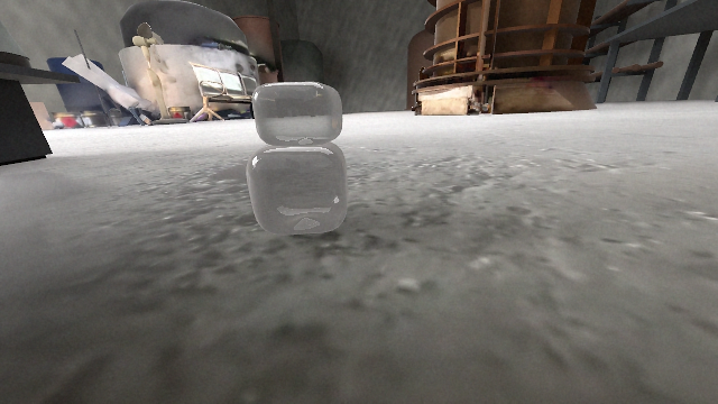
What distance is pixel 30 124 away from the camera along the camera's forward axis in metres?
0.41

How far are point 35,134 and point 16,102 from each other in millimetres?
49

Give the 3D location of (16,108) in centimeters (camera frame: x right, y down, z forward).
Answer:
(-53.8, -14.7, 39.0)

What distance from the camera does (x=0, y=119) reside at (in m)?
0.37

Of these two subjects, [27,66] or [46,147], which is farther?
[46,147]

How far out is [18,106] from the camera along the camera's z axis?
39.4 cm

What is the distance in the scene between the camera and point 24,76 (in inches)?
14.57

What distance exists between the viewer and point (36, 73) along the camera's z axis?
0.38m

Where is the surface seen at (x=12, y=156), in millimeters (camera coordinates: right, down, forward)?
(-526, -69, 378)

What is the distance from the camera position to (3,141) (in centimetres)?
36.9

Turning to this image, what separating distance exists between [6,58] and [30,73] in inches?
0.98

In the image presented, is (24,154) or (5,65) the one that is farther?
(24,154)

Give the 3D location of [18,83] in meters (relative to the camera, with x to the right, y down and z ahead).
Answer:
(-0.545, -0.189, 0.398)

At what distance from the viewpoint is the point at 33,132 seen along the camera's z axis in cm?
41.0

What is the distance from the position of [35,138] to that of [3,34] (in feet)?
0.49

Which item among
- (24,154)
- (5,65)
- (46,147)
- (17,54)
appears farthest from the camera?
(46,147)

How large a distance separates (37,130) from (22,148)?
4.5 cm

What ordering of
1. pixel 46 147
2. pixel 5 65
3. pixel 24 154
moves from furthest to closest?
pixel 46 147, pixel 24 154, pixel 5 65

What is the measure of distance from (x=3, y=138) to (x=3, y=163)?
3.7 centimetres

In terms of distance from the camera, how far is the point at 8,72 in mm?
340

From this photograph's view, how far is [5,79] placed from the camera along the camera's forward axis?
38.0cm
